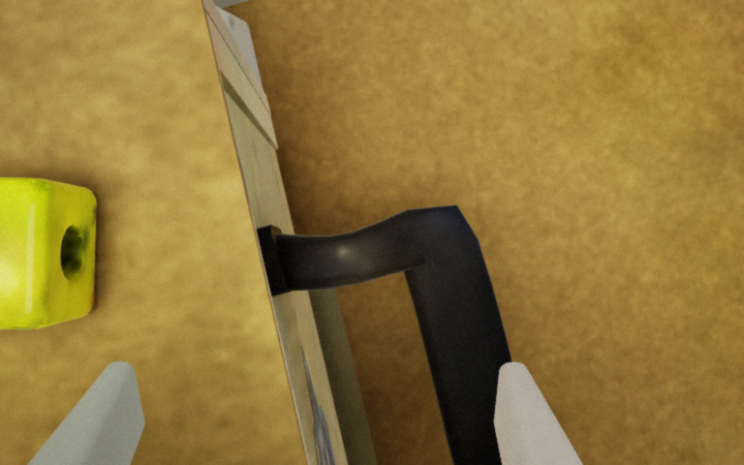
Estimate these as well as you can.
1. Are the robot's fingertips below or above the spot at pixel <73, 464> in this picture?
Above
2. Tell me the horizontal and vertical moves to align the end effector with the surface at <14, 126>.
Left by 0.087 m / up by 0.025 m
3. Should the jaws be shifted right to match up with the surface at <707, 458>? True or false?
True
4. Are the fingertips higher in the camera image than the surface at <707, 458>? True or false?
True
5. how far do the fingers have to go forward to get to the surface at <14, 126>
0.079 m
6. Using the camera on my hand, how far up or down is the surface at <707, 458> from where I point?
Down by 0.233 m
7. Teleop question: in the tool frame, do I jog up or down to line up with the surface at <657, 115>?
Down
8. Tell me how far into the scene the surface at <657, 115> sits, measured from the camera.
0.435 m
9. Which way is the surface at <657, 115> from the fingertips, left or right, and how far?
Right by 0.184 m
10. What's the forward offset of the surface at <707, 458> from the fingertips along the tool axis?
0.207 m
